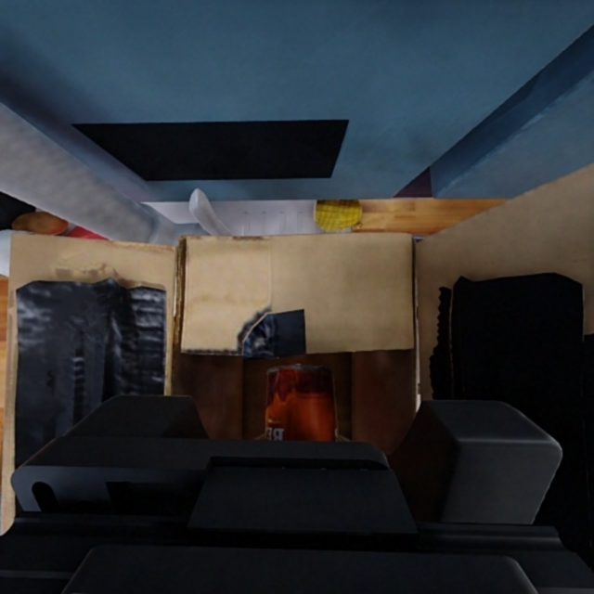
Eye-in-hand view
Operator: how far apart the tap lever at <209, 217> and the tap spout at <70, 190>
In m, please. Reply in plain English.
Robot: As the crow flies, the tap lever at <209, 217> to the tap spout at <70, 190> is 0.055m.
Operator: Find the depth of pixel <38, 474>. In m, please. Reply in plain English.
Robot: The estimated depth of pixel <38, 474> from the camera is 0.033m.
Operator: How far from the camera would you say the tap lever at <209, 217> is? In m, please. Reply in plain English.
Robot: The tap lever at <209, 217> lies at roughly 0.118m from the camera.
Operator: How far is it from pixel <388, 163> over to pixel <3, 329>? In m, please. Reply in plain English.
Robot: Measured point to point, pixel <388, 163> and pixel <3, 329> are 0.367m apart.
Operator: how far pixel <15, 539> from pixel <510, 329>
In m, please. Reply in plain English.
Robot: The straight-line distance between pixel <15, 539> and pixel <510, 329> is 0.110m.
Operator: Tell me how far into the scene the tap spout at <70, 190> sits, measured from the camera. In m, please. Reply in plain English.
Robot: The distance between the lens and the tap spout at <70, 190> is 0.090m.
Operator: How far back from the lens is pixel <3, 329>? In m, please. Reply in plain English.
Robot: In this image, the depth of pixel <3, 329> is roughly 0.207m.
